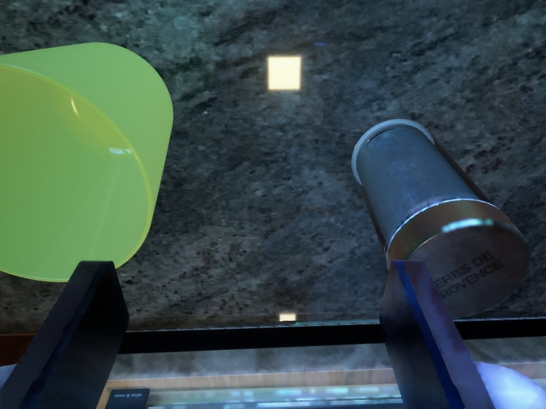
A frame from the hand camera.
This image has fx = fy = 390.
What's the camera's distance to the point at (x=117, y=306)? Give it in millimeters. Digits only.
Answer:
95
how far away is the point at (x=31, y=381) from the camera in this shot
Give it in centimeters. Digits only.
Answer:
6.5
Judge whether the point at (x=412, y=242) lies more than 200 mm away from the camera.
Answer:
Nope
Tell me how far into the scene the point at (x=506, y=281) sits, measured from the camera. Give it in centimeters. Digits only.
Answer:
13.4
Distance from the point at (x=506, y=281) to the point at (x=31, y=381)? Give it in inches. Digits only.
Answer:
5.4
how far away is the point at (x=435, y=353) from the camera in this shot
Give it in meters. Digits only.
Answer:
0.069
